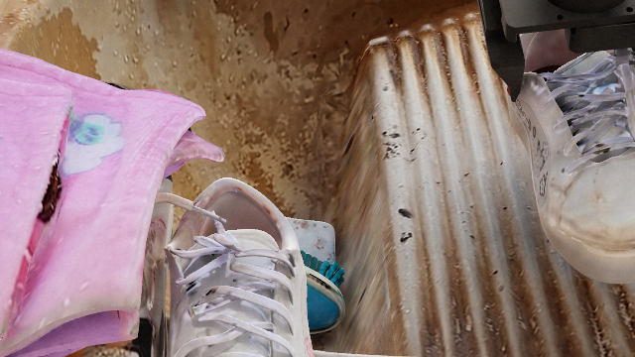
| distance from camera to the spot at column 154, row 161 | 0.49 metres. |
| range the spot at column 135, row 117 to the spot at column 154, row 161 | 0.06 metres. |
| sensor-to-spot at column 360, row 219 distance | 0.90 metres. |
